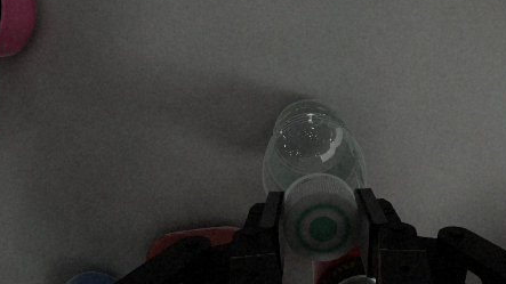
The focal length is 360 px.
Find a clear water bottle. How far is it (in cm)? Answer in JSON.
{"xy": [302, 146], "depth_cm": 16.9}
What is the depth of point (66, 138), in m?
0.32
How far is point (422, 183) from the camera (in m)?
0.33
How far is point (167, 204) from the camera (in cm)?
33.8
